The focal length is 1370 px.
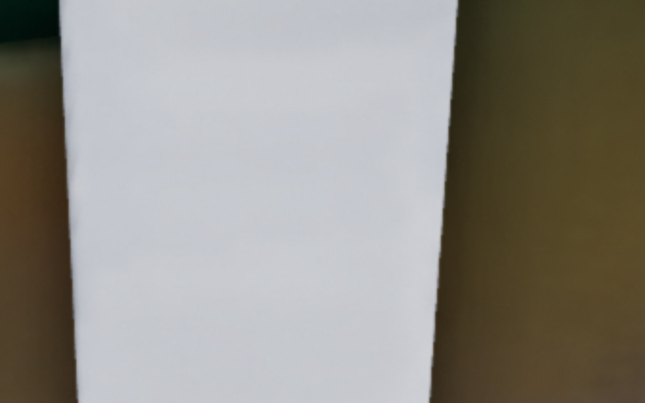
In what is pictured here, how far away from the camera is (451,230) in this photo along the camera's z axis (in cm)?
18.6

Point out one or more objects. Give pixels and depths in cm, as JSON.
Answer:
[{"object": "white block", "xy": [247, 46], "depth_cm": 15.7}]

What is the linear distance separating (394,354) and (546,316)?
0.03 meters

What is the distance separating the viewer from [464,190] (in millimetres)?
185

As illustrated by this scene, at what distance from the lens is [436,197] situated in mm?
165

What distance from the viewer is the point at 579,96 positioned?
7.15 inches

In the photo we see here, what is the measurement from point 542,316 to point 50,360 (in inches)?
2.70

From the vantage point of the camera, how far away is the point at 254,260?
0.17m

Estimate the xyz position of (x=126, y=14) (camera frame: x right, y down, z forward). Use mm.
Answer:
(-22, -21, 155)

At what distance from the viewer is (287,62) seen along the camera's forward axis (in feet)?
0.52

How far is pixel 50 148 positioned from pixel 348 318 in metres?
0.05

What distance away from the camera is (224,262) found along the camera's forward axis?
6.51 inches

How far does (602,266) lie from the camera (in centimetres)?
18.9

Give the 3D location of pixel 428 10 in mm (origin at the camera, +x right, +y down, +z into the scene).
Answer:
(12, -22, 157)
